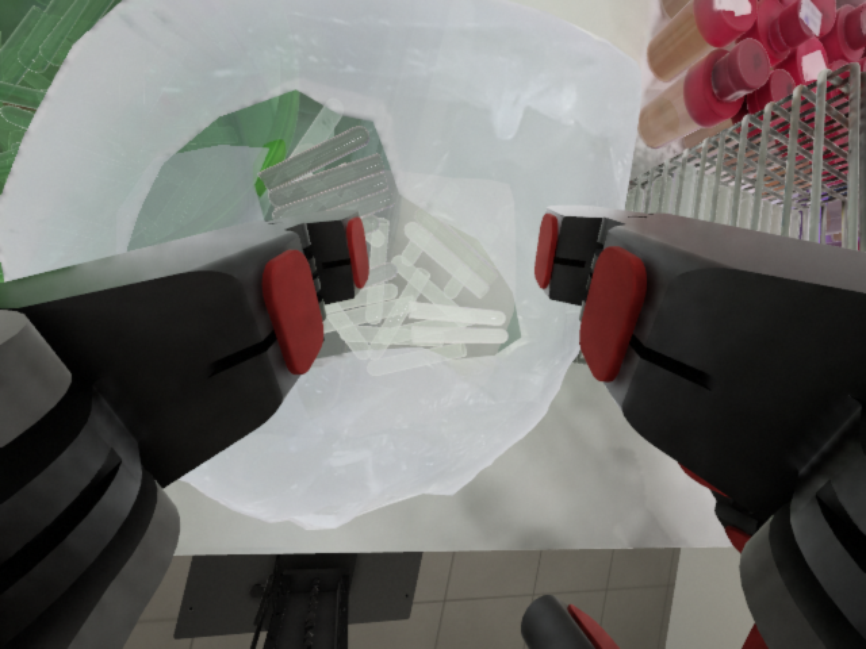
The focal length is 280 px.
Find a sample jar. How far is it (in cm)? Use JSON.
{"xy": [669, 116], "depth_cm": 25.3}
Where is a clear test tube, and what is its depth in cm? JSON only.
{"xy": [458, 331], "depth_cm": 20.0}
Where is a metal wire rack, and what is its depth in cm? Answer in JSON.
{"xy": [854, 177], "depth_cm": 11.5}
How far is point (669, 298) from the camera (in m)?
0.054
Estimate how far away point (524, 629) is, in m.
0.135
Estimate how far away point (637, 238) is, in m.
0.069
